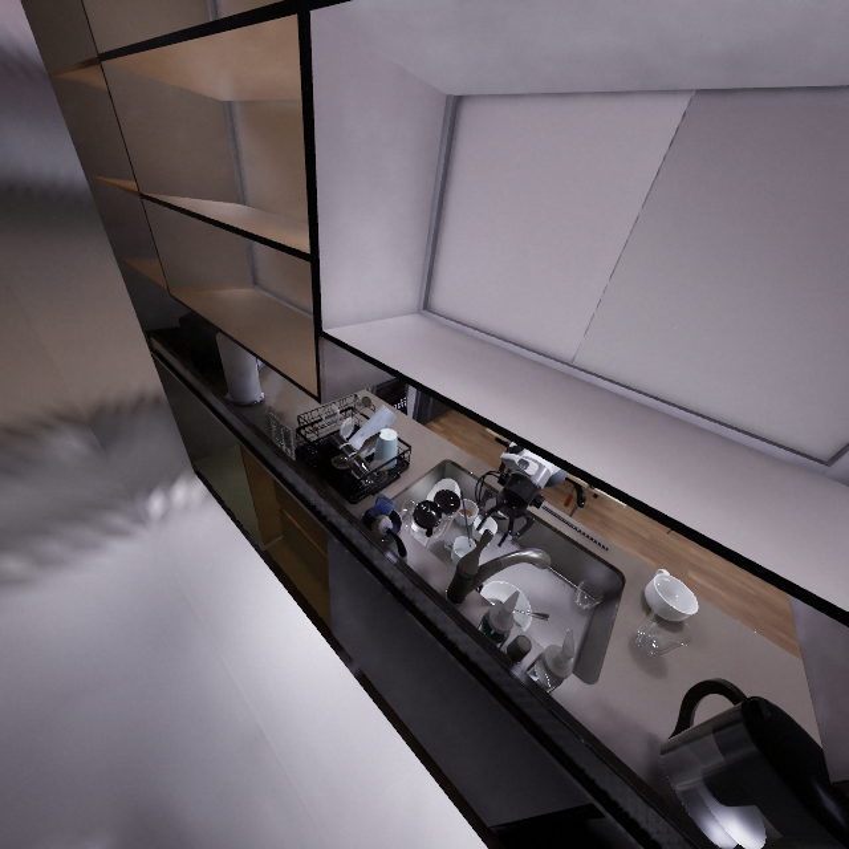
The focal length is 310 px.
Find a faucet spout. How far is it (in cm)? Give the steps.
Pixel: (483, 575)
Endpoints: (448, 587), (541, 550)
Span in pixels = √((541 - 448)² + (587 - 550)²) = 100 px
Real span ≈ 25.5 cm
Depth = focal length · real span / span in pixels = 310 · 25.5 / 100 = 79.0 cm
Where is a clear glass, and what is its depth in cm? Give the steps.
Pixel: (663, 641)
Endpoints: (644, 653), (681, 616)
Span in pixels = √((681 - 644)² + (653 - 616)²) = 52 px
Real span ≈ 13.2 cm
Depth = focal length · real span / span in pixels = 310 · 13.2 / 52 = 78.7 cm
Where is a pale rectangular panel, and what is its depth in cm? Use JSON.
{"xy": [520, 220], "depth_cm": 60.2}
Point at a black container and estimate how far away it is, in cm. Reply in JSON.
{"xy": [691, 762], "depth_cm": 57.8}
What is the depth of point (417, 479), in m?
1.183
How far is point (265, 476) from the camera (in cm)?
148.2
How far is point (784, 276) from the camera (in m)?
0.424
